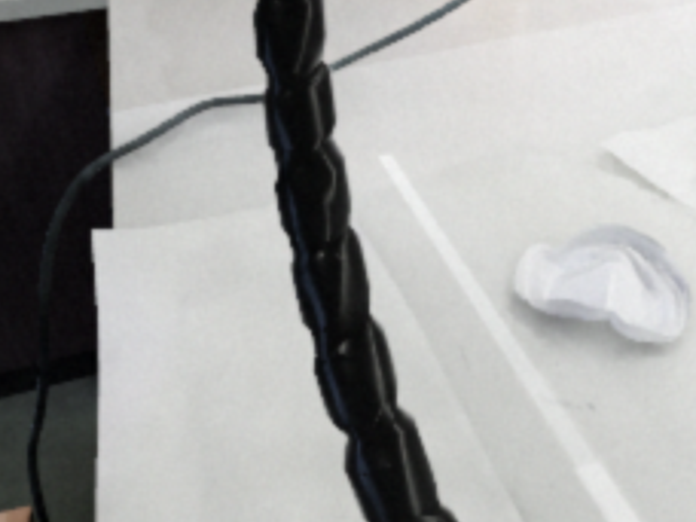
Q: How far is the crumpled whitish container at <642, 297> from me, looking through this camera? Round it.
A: 39 centimetres
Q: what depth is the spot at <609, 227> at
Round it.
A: 40 centimetres
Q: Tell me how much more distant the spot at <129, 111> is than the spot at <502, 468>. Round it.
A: 27 centimetres
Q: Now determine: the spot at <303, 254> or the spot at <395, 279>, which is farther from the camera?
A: The spot at <395, 279>
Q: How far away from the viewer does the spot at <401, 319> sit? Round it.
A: 39 centimetres
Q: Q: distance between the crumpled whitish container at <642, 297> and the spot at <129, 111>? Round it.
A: 46 centimetres
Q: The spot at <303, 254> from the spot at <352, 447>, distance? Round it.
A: 3 centimetres
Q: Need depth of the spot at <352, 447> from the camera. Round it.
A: 10 centimetres
